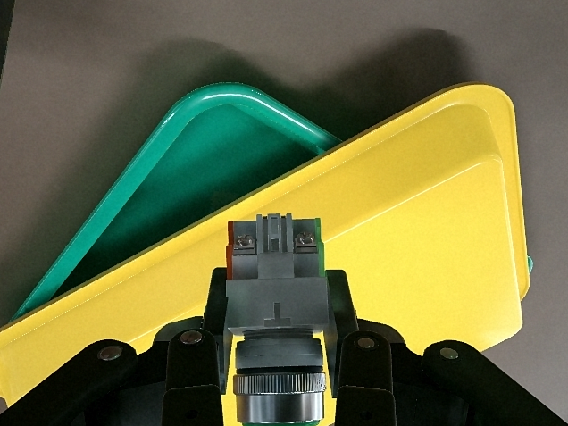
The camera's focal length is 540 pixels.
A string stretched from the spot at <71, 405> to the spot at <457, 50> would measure 257 millimeters.
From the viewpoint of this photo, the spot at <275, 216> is 165 millimeters away.
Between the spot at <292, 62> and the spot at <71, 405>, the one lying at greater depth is the spot at <292, 62>.
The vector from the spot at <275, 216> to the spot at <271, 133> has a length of 129 millimeters.
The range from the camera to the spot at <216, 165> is 291 millimeters.
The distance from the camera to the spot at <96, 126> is 256 millimeters.
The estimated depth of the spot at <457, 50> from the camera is 290 millimeters.
